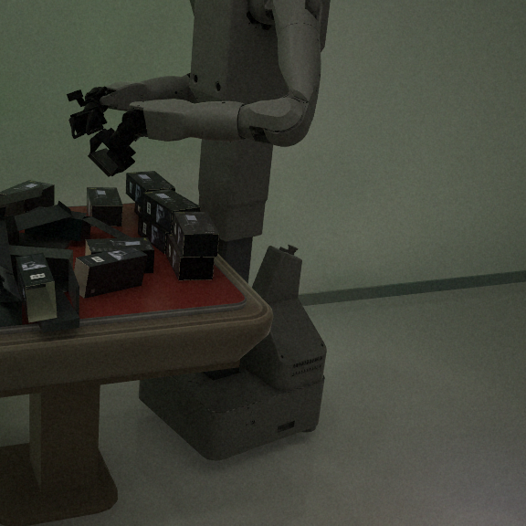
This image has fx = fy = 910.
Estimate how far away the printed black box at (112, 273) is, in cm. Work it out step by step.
Actual size: about 10.9 cm
Endpoints: (108, 251), (116, 291)
Size in pixels = sqrt((116 - 108)^2 + (291 - 251)^2) = 41 px
Distance = focal length * actual size / size in pixels = 910 * 10.9 / 41 = 241.9 cm
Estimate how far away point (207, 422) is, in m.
2.979
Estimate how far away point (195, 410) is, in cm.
302.5
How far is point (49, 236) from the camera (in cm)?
272.2
